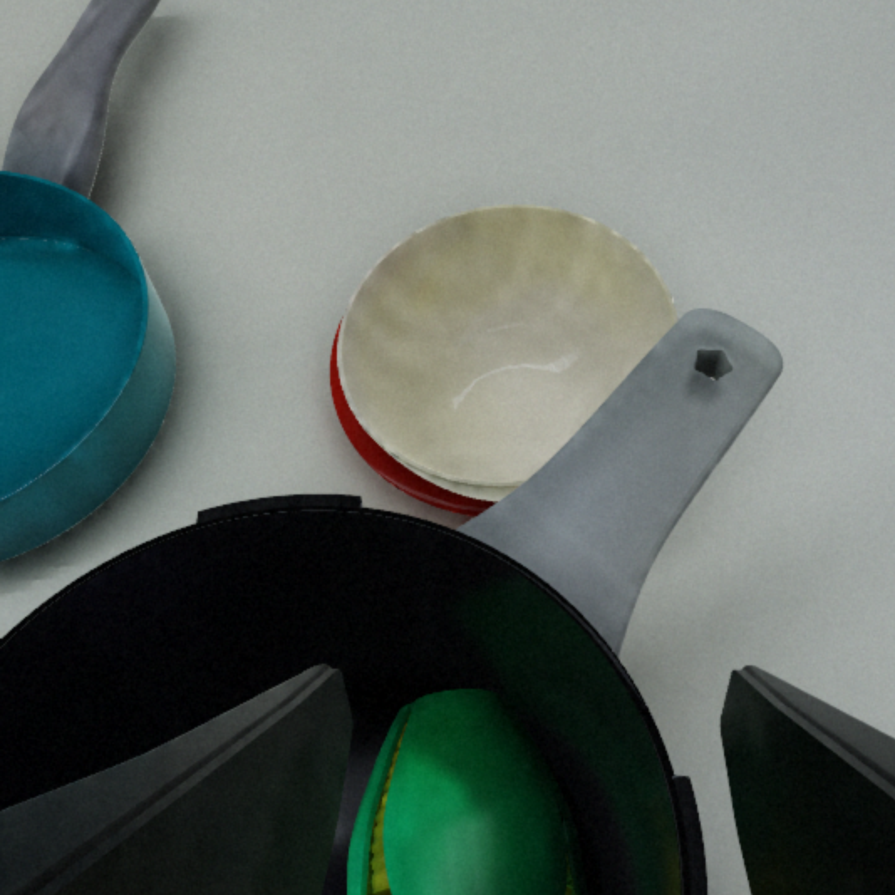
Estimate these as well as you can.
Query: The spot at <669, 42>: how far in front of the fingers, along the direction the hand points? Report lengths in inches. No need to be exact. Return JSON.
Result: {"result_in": 11}
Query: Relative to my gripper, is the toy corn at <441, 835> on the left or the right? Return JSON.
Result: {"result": "left"}
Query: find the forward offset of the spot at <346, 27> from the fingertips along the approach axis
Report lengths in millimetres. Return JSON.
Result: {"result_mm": 285}
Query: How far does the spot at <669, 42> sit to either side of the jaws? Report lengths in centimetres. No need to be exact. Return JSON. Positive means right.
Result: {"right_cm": 5}
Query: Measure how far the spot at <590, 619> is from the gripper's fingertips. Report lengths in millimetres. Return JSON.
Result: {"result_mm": 47}
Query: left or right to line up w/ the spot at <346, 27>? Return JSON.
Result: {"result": "left"}
